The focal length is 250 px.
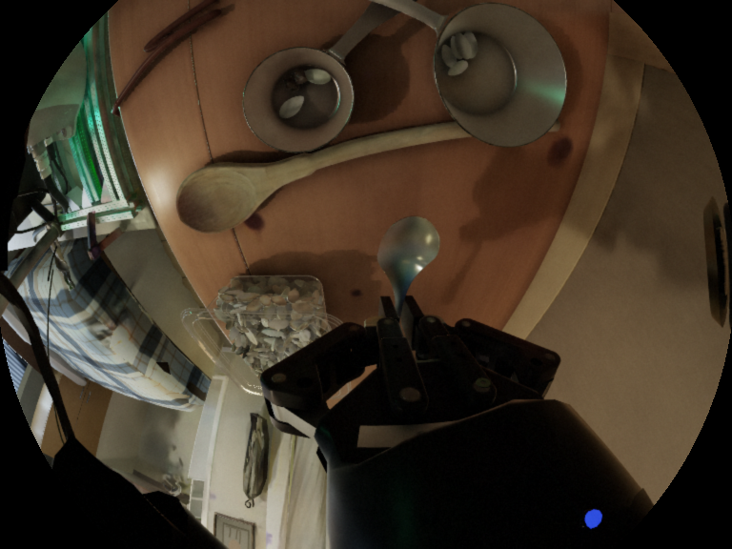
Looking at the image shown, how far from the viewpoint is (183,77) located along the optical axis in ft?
0.34

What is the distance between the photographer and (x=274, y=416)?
0.08 metres

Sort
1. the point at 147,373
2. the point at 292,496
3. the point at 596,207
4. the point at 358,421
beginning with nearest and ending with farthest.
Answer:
the point at 358,421
the point at 596,207
the point at 147,373
the point at 292,496

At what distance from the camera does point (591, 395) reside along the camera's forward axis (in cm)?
15.3

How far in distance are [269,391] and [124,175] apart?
41.5 cm

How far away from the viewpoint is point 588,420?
149mm

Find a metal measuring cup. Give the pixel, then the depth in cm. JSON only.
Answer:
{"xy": [515, 107], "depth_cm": 12.3}

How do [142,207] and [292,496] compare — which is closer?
[142,207]

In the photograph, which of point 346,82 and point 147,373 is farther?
point 147,373

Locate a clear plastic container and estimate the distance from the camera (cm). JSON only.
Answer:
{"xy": [212, 335], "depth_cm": 20.5}

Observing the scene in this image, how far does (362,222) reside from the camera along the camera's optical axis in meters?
0.20

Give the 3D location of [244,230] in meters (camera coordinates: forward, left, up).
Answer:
(0.196, 0.103, 0.037)

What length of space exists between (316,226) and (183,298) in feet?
5.73

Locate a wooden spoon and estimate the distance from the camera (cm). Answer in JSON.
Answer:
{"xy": [220, 193], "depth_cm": 16.5}

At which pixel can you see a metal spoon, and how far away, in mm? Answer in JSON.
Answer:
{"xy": [409, 244], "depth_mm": 137}

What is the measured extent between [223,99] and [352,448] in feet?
0.65

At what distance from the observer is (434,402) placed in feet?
0.25

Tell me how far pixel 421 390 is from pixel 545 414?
0.04 meters

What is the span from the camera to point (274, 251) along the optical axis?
214 millimetres

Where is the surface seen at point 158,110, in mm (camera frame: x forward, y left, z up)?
(114, 152, 120)

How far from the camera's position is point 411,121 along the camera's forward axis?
0.473 feet
